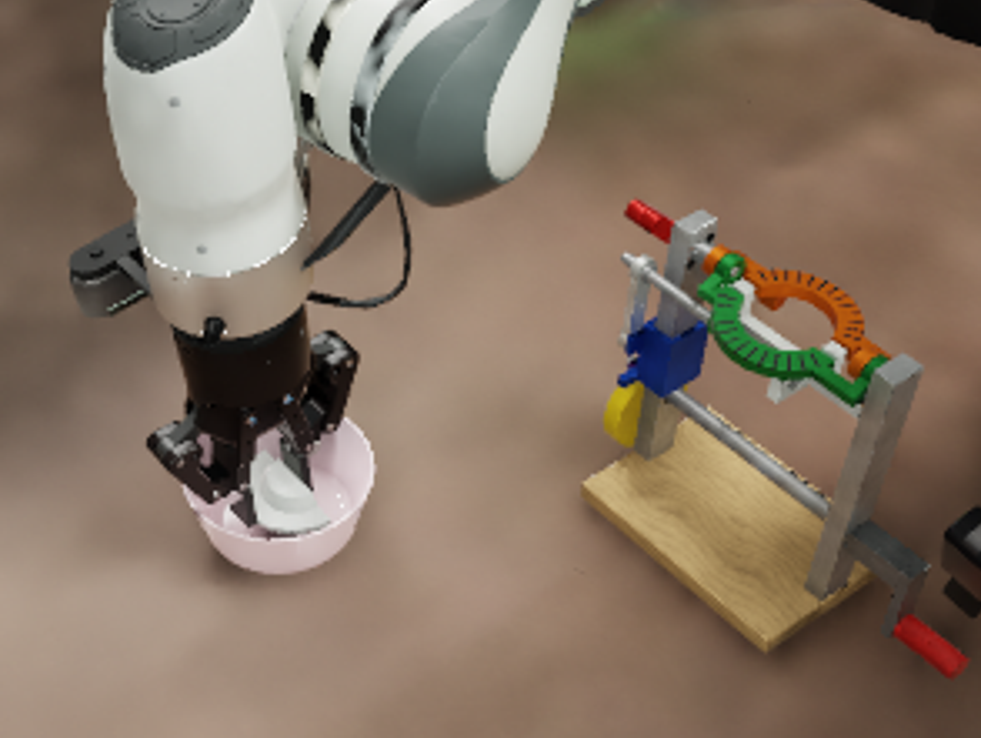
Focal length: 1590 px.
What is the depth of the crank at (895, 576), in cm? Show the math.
Physical span: about 9.1 cm
Edges: (870, 517), (935, 667)
Span in pixels = sqrt((935 - 870)^2 + (667 - 517)^2) = 163 px
Distance from the camera = focal length * physical span / span in pixels = 1590 * 9.1 / 163 = 88.8 cm
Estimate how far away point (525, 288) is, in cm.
115.4
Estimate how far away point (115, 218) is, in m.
1.235
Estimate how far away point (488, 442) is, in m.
1.059
